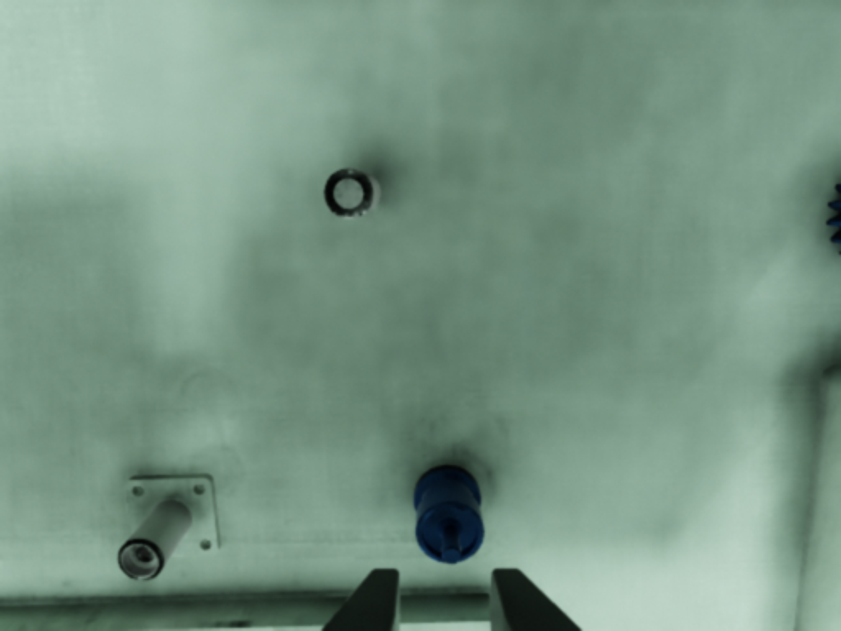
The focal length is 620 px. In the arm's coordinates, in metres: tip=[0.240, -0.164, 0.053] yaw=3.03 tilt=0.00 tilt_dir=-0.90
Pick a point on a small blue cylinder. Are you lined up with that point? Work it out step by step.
Small blue cylinder: pixel (455, 538)
Going straight down, the gripper lands at: (441, 535)
Error right in the picture ≈ 0.003 m
Error up in the picture ≈ 0.002 m
Picture right, in the arm's axes = (cos(yaw), sin(yaw)) = (cos(3.03), sin(3.03)) = (-0.994, 0.111)
Picture up, in the arm's axes = (-sin(yaw), cos(yaw)) = (-0.111, -0.994)
Move = error right × picture right + error up × picture up = 0.003 × (-0.994, 0.111) + 0.002 × (-0.111, -0.994) = (-0.003, -0.002) m
New position = tip + move = (0.240, -0.164) + (-0.003, -0.002) = (0.237, -0.166) m
Length of the move = √((-0.003)² + (-0.002)²) = 0.004 m
Lined up (within 0.02 m)? 0.004 < 0.02, so yes
